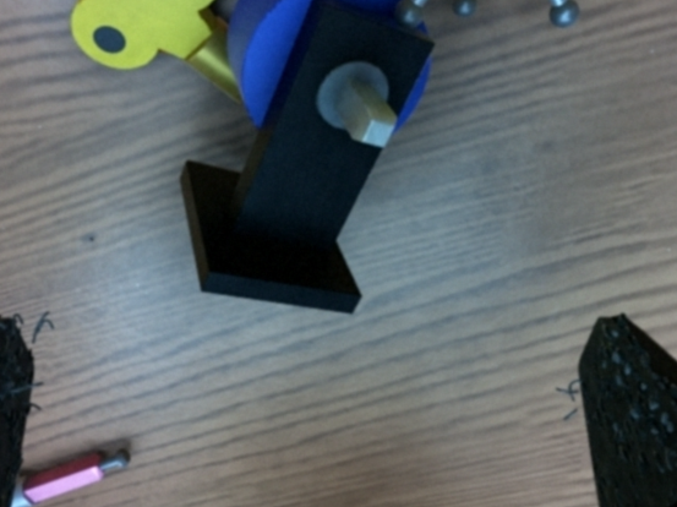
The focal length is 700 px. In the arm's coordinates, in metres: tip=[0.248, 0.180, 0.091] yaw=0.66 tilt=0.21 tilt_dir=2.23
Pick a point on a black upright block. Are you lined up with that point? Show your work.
Black upright block: pixel (300, 178)
Going straight down, the gripper lands at: (311, 145)
Error right in the picture ≈ -0.003 m
Error up in the picture ≈ -0.009 m
Picture right, in the arm's axes = (cos(yaw), sin(yaw)) = (cos(0.66), sin(0.66)) = (0.790, 0.613)
Picture up, in the arm's axes = (-sin(yaw), cos(yaw)) = (-0.613, 0.790)
Move = error right × picture right + error up × picture up = -0.003 × (0.790, 0.613) + (-0.009) × (-0.613, 0.790) = (0.003, -0.009) m
New position = tip + move = (0.248, 0.180) + (0.003, -0.009) = (0.251, 0.171) m
Length of the move = √(0.003² + (-0.009)²) = 0.009 m
Lined up (within 0.02 m)? 0.009 < 0.02, so yes
